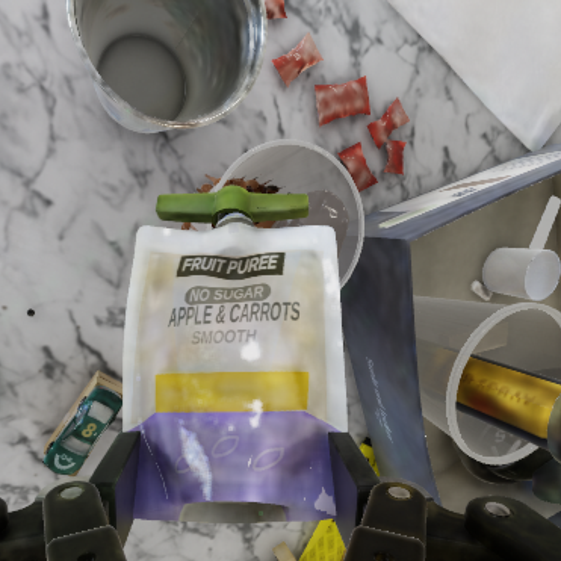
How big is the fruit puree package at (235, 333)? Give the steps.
Actual size ≈ 11.2 cm
Edge pixels: (235, 213), (235, 522)
Size in pixels = 522 - 213 = 309 px
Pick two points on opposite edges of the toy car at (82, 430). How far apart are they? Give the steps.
Actual size ≈ 7.3 cm
Edge pixels: (53, 472), (112, 390)
Size in pixels = sqrt((112 - 53)^2 + (472 - 390)^2) = 101 px
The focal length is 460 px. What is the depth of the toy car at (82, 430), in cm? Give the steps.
Depth = focal length * actual size / size in pixels = 460 * 7.3 / 101 = 33.2 cm
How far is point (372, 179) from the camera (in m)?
0.402
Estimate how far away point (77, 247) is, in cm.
34.4
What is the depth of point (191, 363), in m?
0.142
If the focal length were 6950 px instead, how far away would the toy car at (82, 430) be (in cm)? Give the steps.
Depth = focal length * actual size / size in pixels = 6950 * 7.3 / 101 = 502.3 cm
